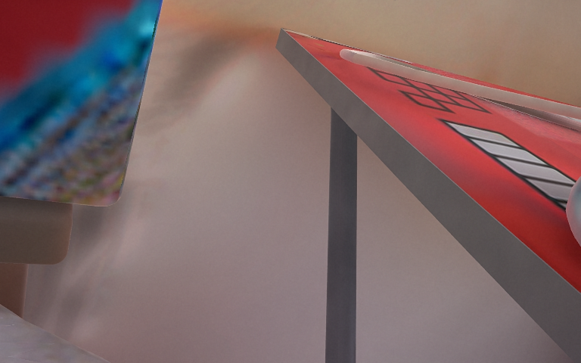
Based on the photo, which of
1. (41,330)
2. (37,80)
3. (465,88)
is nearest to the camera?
(41,330)

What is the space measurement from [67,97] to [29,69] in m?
0.01

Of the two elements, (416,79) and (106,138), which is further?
(416,79)

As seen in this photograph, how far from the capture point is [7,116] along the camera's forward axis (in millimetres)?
185

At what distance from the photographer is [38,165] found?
197 millimetres

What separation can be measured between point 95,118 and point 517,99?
24.4 cm

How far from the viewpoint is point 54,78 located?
0.18 meters

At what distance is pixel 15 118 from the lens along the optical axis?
186mm

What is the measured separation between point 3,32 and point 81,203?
6.8 centimetres

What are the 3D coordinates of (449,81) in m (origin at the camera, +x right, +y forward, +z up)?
(0.098, 0.329, 0.062)

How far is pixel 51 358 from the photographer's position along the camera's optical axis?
14.6 cm

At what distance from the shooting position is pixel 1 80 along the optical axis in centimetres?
17.9

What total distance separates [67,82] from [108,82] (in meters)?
0.01

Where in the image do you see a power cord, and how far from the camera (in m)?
(418, 75), 0.334 m

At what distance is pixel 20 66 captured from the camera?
17.9cm

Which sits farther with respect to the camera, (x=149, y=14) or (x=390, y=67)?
(x=390, y=67)

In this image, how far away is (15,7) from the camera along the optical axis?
170mm

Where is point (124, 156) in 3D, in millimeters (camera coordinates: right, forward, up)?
(-64, 207, 10)
